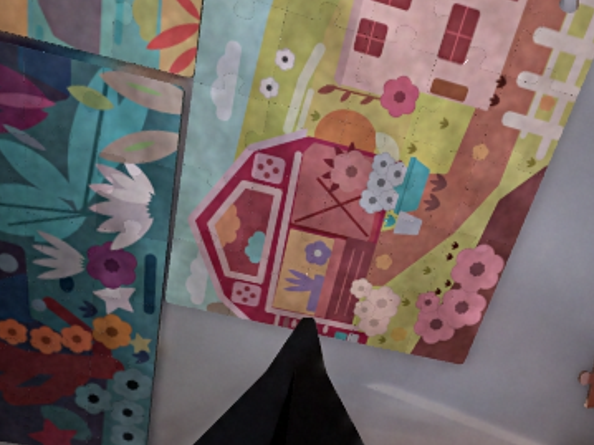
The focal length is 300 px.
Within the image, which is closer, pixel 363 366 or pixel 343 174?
pixel 343 174

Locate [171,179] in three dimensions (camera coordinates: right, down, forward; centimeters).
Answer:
(-7.9, -2.8, 21.1)

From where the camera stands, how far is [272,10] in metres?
0.175

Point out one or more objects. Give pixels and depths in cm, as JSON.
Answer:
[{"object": "colourful jigsaw puzzle", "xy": [363, 235], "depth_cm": 20.6}]

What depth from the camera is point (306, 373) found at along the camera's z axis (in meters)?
0.077

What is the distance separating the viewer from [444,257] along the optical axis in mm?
203

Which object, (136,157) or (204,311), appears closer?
(136,157)

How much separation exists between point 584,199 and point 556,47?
4.02 inches

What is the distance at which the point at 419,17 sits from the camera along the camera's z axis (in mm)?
165

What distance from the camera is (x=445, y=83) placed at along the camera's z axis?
0.565 feet

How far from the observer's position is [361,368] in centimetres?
23.9

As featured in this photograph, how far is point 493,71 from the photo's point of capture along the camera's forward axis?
0.547 ft

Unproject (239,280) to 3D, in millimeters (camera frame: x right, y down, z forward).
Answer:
(-38, 41, 226)

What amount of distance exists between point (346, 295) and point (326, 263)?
0.094 feet

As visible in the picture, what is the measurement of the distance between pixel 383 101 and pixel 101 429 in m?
0.336

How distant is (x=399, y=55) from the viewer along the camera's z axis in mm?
172

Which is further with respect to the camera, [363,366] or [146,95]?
[363,366]
